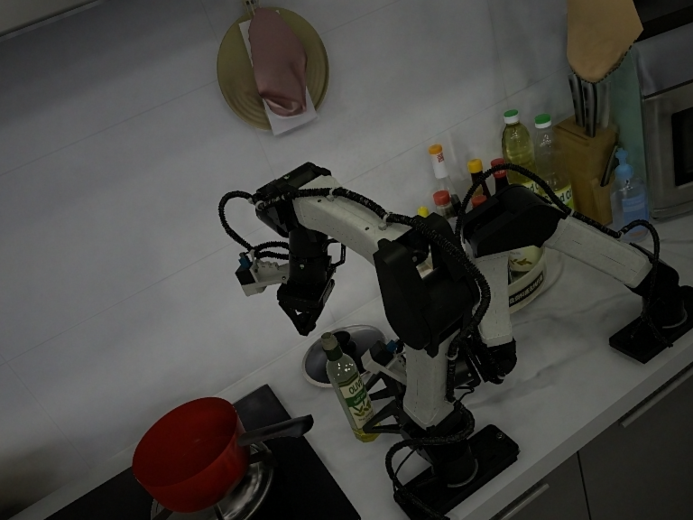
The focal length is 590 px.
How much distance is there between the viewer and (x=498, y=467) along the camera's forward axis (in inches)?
34.70

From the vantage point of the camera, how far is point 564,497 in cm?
100.0

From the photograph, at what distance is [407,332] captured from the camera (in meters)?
0.65

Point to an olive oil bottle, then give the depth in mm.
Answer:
(354, 405), 982 mm

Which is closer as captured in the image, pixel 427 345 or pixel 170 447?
pixel 427 345

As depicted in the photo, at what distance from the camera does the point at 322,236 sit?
0.80 meters

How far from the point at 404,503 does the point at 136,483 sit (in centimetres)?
56.5

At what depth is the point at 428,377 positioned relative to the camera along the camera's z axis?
72.6 centimetres

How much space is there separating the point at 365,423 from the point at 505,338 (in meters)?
0.27

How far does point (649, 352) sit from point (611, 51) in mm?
523

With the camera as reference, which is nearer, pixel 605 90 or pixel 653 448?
pixel 653 448

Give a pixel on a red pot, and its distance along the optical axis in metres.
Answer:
[211,436], 1.081 metres

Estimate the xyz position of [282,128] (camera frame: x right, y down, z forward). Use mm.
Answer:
(-124, -255, 1137)

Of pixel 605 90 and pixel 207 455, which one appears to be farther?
pixel 605 90

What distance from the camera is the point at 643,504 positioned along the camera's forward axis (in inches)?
44.66

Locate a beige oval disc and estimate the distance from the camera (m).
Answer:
(238, 84), 1.084 m

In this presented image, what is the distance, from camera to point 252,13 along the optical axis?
3.466 ft

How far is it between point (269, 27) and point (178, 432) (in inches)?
29.48

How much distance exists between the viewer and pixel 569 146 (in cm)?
131.1

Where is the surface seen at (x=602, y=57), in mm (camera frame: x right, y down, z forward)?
(451, -357, 1034)
